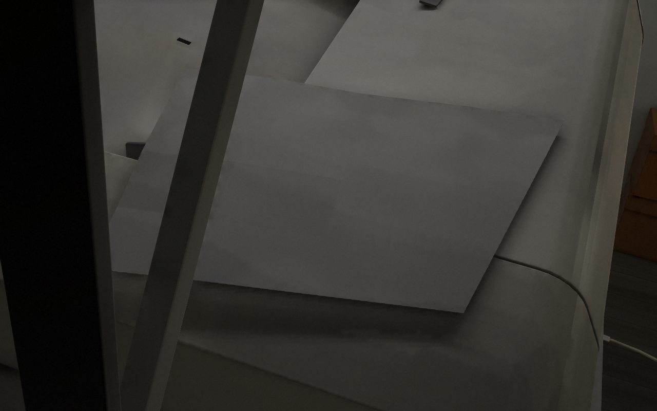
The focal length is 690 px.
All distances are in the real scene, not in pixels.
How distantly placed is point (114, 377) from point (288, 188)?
0.23m

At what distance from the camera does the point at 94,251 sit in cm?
16.5

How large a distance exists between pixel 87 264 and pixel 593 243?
317 mm

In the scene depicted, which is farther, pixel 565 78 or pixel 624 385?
pixel 624 385

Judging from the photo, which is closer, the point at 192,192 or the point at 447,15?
the point at 192,192

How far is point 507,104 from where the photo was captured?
465mm

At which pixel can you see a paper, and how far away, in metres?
(367, 163), 0.422 metres

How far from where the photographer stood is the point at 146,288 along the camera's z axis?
23.9 centimetres

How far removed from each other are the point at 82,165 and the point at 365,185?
0.27 m

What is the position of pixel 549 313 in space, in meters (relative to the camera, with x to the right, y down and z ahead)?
(0.113, 0.055, 0.353)

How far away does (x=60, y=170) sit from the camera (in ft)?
0.51

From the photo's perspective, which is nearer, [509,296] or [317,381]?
[317,381]

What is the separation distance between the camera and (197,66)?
54.0 centimetres

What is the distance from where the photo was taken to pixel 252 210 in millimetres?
394

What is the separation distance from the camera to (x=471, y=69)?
493mm

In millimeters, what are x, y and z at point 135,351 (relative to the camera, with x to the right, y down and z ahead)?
(-67, 51, 239)

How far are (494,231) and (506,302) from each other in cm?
4.4

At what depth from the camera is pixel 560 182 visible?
1.361ft
